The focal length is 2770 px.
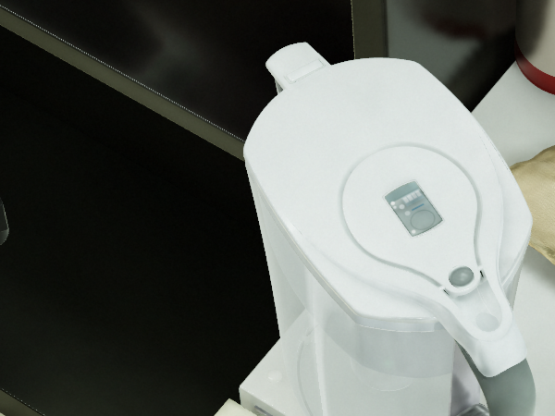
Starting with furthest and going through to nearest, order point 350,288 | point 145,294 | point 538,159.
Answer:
point 145,294 → point 538,159 → point 350,288

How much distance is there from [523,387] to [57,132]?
1421 mm

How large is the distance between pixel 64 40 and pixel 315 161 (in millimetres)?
609

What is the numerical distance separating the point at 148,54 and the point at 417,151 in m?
0.592

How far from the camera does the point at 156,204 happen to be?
2918mm

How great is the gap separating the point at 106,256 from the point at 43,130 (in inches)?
7.16

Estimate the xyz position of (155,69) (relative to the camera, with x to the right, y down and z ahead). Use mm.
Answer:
(-97, -110, 2203)

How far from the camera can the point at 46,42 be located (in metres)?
2.243

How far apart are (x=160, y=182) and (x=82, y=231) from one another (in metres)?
0.100

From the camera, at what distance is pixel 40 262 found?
2885 millimetres

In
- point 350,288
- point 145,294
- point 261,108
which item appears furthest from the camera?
point 145,294

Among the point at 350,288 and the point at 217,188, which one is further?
the point at 217,188

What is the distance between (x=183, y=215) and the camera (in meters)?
2.908

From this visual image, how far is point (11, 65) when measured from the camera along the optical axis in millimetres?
2969

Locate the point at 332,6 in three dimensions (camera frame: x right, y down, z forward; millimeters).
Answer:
(44, -162, 2229)

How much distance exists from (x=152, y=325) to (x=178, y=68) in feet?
2.209

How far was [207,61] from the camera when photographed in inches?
86.81

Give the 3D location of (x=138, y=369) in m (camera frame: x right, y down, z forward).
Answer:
(-0.141, 0.164, 2.804)

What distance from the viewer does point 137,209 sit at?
291.6 centimetres

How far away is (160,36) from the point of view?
222.2 centimetres

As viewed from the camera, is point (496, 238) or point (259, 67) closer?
point (496, 238)

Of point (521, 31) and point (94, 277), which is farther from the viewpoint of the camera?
point (94, 277)

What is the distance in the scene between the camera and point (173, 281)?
286.2 cm
